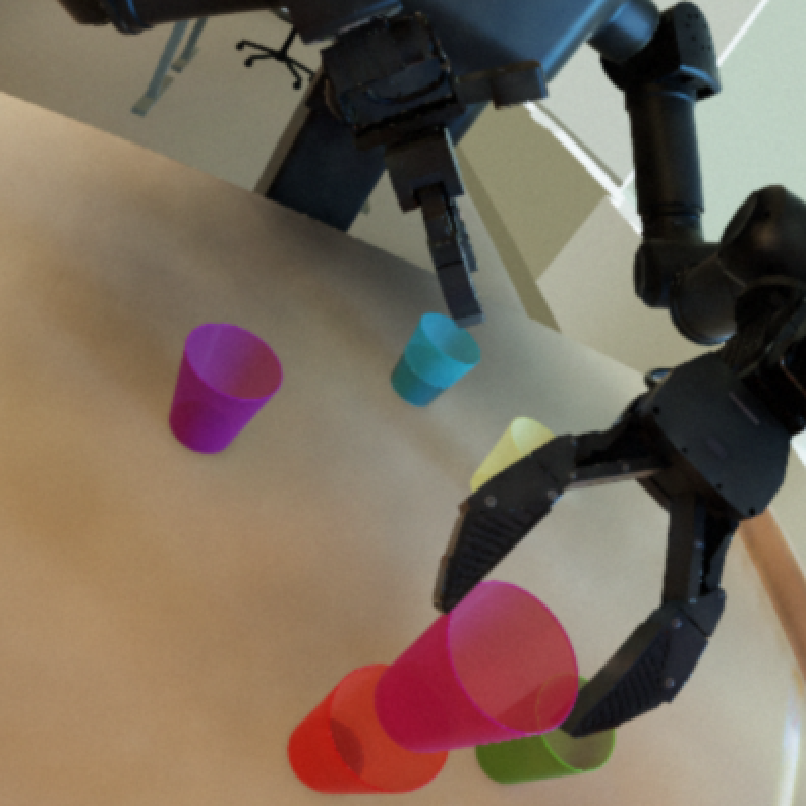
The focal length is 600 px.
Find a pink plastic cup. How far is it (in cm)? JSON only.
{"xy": [450, 666], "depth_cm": 21.3}
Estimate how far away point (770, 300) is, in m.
0.307
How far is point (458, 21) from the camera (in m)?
0.567
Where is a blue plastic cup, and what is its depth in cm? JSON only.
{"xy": [446, 359], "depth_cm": 59.3}
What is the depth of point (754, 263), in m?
0.335
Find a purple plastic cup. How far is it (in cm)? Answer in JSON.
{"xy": [239, 389], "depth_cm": 47.6}
